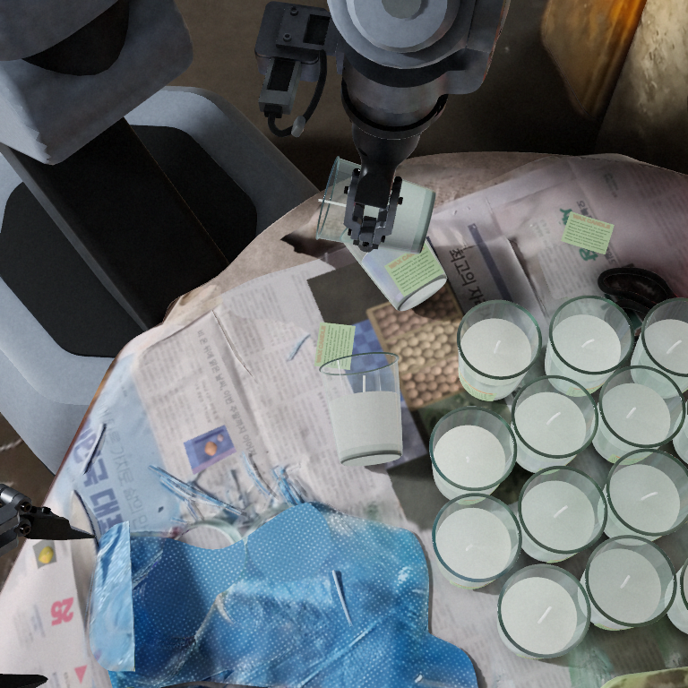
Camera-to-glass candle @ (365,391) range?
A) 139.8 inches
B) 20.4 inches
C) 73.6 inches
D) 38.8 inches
D)
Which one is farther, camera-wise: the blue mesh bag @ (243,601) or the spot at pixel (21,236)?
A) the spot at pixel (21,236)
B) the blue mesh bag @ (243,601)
A)
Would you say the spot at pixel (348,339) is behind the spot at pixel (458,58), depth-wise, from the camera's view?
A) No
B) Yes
B)
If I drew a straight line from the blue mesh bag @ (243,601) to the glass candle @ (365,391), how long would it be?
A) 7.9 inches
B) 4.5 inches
A)
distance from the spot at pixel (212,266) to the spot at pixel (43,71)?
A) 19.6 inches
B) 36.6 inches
A)
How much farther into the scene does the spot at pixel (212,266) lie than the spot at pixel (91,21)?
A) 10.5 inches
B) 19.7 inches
B)
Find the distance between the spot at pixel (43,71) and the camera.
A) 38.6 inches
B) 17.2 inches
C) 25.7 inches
A)
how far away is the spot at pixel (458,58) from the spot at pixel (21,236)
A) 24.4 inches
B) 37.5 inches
B)
